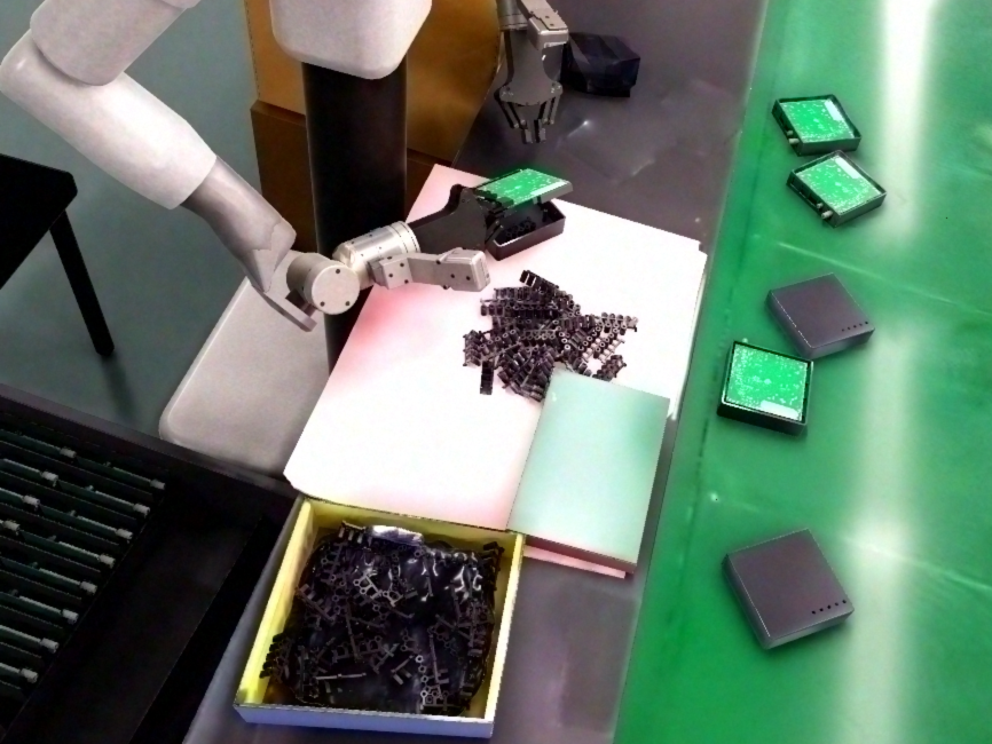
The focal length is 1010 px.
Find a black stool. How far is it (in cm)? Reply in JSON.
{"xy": [22, 188], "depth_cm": 163.8}
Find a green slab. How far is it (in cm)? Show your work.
Location: (608, 487)
Endpoints: (529, 453), (652, 486)
Apparent size = sqrt((652 - 529)^2 + (486 - 453)^2) = 127 px
Actual size: about 14.3 cm
Distance = focal length * actual size / apparent size = 1010 * 14.3 / 127 = 113.7 cm
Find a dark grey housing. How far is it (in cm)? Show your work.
Location: (796, 562)
Endpoints: (764, 541), (810, 632)
Apparent size = sqrt((810 - 764)^2 + (632 - 541)^2) = 102 px
Actual size: about 11.3 cm
Distance = focal length * actual size / apparent size = 1010 * 11.3 / 102 = 111.9 cm
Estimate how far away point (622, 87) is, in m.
1.539
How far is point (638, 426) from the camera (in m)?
1.167
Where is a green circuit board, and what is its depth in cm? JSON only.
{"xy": [530, 181], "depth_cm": 131.4}
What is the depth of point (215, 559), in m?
1.323
